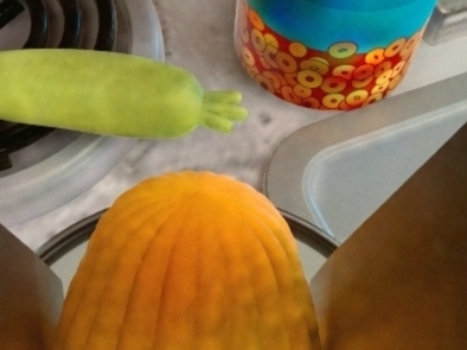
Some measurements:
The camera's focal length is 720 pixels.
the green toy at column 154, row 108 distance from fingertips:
105 mm
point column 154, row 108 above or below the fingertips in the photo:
above
